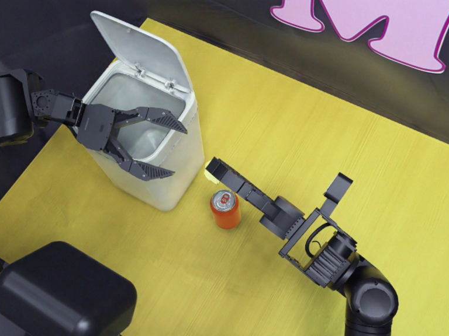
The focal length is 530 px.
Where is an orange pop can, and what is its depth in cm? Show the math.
Pixel: (223, 199)
Endpoints: (212, 212), (239, 206)
Apparent size = √((239 − 212)² + (212 − 206)²) = 28 px
Physical size ≈ 6.4 cm
Distance from the camera = focal length × physical size ÷ apparent size = 530 × 6.4 ÷ 28 = 121.1 cm
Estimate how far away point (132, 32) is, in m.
0.995
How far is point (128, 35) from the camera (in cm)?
101.7
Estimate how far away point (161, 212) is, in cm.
131.0
